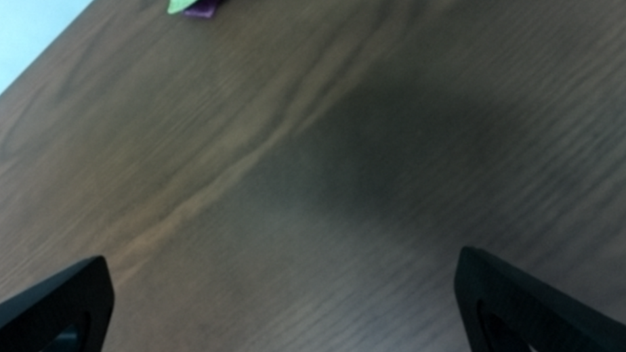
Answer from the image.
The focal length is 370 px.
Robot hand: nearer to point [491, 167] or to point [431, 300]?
point [431, 300]
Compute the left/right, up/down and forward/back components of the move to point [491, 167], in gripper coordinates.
right 107 millimeters; down 24 millimeters; forward 94 millimeters
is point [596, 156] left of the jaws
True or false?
false
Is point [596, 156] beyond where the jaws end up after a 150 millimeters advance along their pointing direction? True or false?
false
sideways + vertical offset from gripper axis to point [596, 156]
right 147 millimeters; down 11 millimeters
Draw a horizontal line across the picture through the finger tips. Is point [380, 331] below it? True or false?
true
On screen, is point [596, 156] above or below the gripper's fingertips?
above
